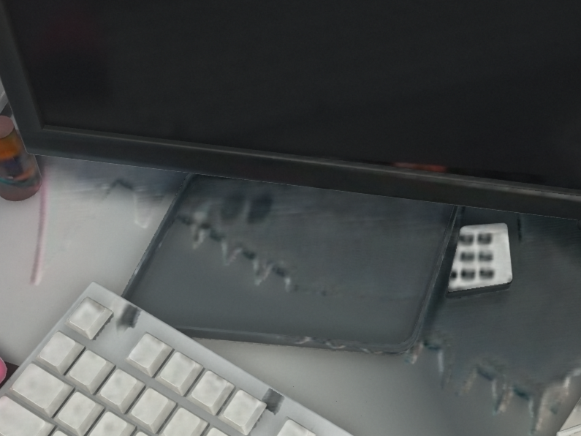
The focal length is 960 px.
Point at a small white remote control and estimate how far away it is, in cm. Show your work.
Location: (480, 272)
Opposite edges: (473, 225), (479, 294)
Apparent size = √((479 - 473)² + (294 - 225)²) = 69 px
True size ≈ 4.2 cm
Distance = focal length · true size / apparent size = 960 · 4.2 / 69 = 58.4 cm
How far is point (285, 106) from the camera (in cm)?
44.3
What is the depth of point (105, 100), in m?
0.45
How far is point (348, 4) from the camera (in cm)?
38.7
